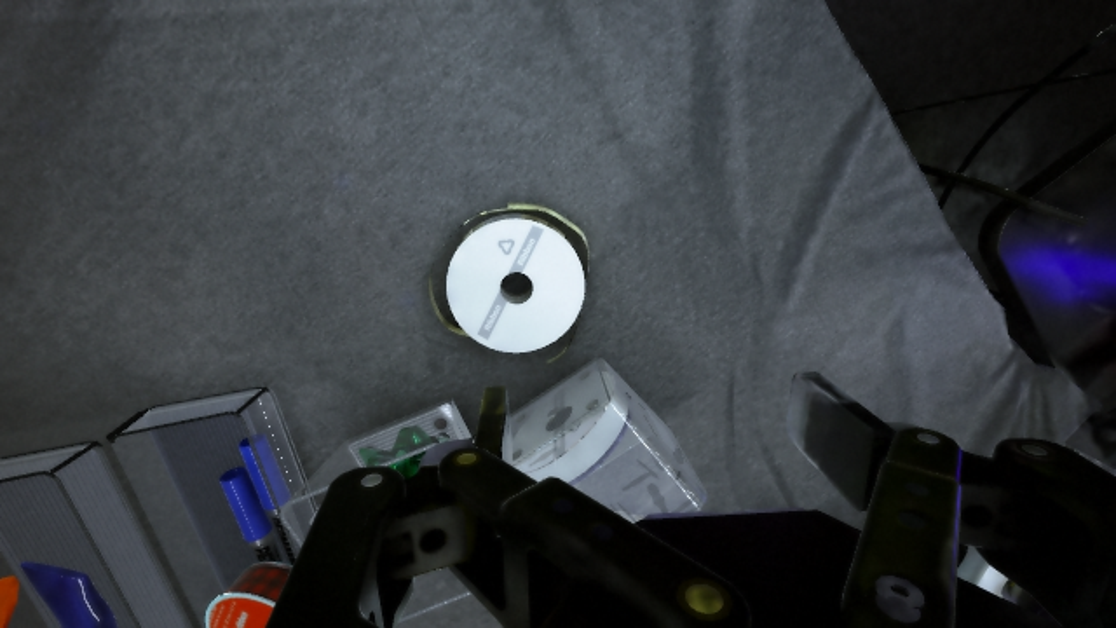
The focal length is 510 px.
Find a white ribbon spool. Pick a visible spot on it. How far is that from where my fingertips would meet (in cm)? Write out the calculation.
Where the fingertips would meet: at (644, 390), depth ≈ 16.9 cm
White ribbon spool: at (473, 271), depth ≈ 30.2 cm
Ahead = object depth - fingertip depth = 30.2 - 16.9 = 13.3 cm
Right of the fingertips ≈ -7.8 cm
Down from the fingertips ≈ -5.0 cm
Total distance = √(ahead² + right² + down²) = √(13.3² + (-7.8)² + (-5.0)²) = 16.2 cm
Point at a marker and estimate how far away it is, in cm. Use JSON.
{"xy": [248, 522], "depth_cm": 33.0}
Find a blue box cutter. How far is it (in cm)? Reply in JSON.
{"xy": [79, 602], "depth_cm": 30.3}
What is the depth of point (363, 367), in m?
0.334
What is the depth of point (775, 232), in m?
0.334
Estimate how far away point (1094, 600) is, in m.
0.090
